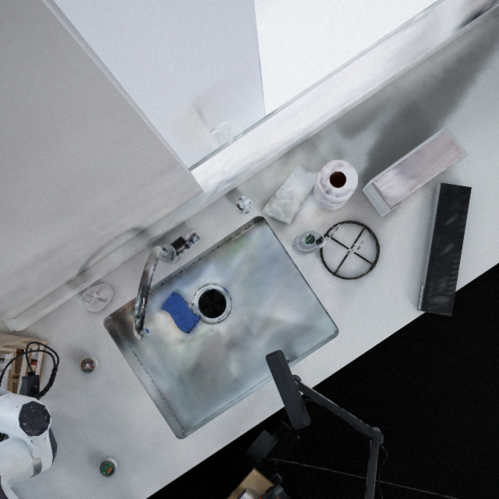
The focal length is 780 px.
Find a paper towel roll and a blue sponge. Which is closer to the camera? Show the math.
Paper towel roll: pixel (337, 189), depth ≈ 195.2 cm
Blue sponge: pixel (186, 322), depth ≈ 237.9 cm
Comparison: 195.2 < 237.9
Closer: paper towel roll
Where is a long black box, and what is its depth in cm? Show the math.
Position in the image: (444, 265)
Opposite edges: (434, 313), (454, 184)
Size in the image = √((454 − 434)² + (313 − 184)²) = 131 px
Physical size ≈ 35.7 cm
Distance = focal length × physical size ÷ size in the image = 780 × 35.7 ÷ 131 = 212.6 cm
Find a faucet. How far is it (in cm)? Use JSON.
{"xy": [178, 246], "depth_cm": 215.5}
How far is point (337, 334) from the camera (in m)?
2.220
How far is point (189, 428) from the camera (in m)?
2.376
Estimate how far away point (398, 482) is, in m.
3.026
